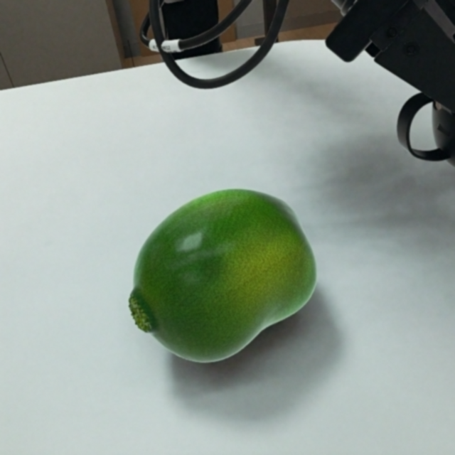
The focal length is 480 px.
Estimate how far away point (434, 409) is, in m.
0.182
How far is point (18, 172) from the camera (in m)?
0.376
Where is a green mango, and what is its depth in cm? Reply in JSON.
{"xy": [214, 306], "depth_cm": 17.1}
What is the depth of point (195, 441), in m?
0.182
